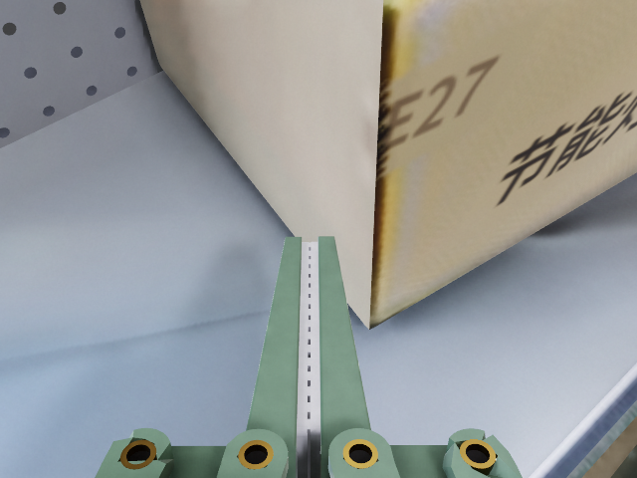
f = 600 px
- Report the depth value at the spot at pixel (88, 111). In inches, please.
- 12 in.
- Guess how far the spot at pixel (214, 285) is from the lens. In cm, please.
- 25 cm.
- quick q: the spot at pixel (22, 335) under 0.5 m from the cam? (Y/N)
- Y.
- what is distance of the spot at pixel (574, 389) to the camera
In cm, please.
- 23 cm.
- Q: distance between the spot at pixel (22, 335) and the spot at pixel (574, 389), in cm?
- 22 cm.
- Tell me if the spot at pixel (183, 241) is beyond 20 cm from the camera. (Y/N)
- Y.
